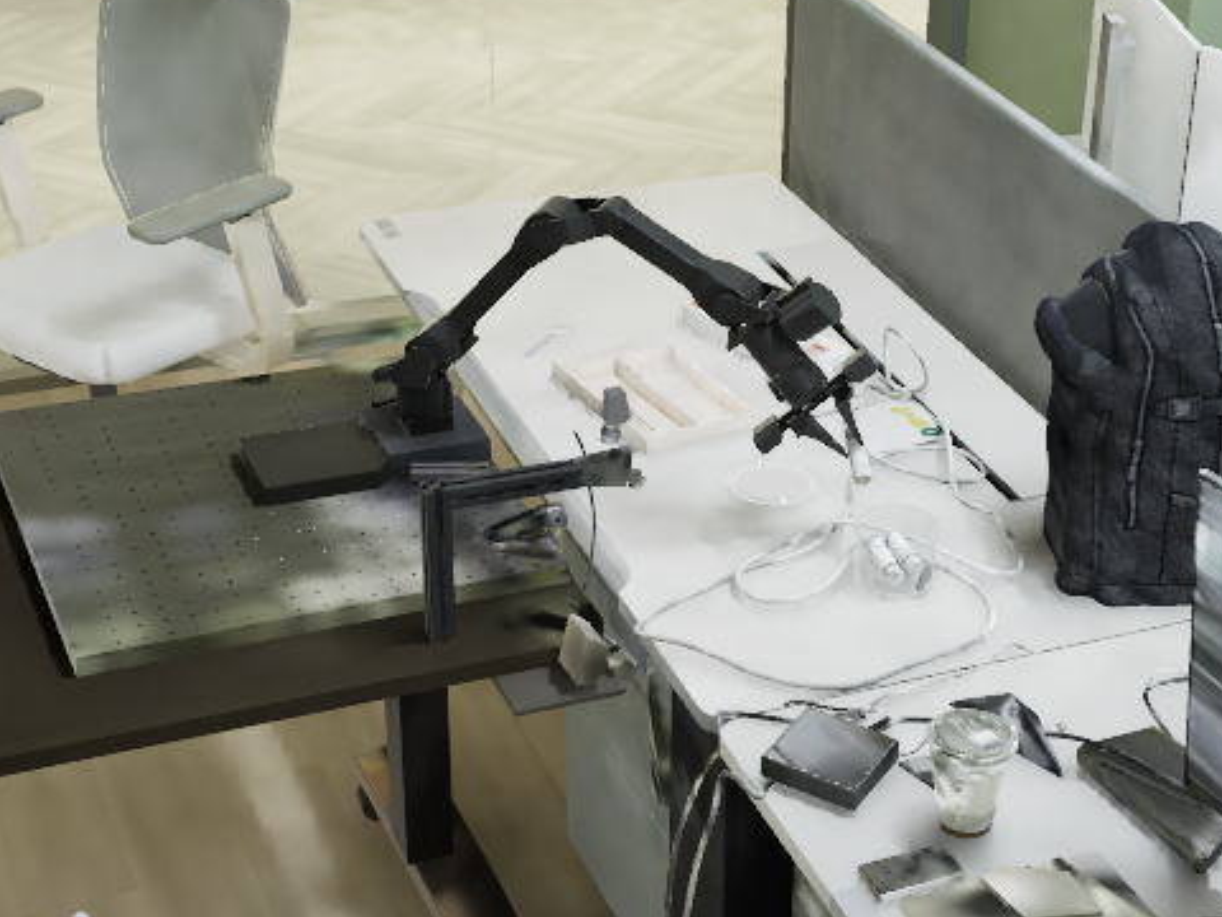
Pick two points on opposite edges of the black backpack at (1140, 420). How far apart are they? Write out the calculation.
Physical span ≈ 48.4 cm
Endpoints: (1140, 224), (1140, 606)
Span in the image = 606 - 224 = 382 px
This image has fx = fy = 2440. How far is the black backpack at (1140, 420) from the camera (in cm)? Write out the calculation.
Distance = focal length · physical span / span in the image = 2440 · 48.4 / 382 = 309.2 cm
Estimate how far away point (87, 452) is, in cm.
324.5
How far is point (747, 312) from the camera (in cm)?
306.2
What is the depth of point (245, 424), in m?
3.344
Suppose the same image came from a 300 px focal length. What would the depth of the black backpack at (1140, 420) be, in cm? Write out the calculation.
Distance = focal length · physical span / span in the image = 300 · 48.4 / 382 = 38.0 cm
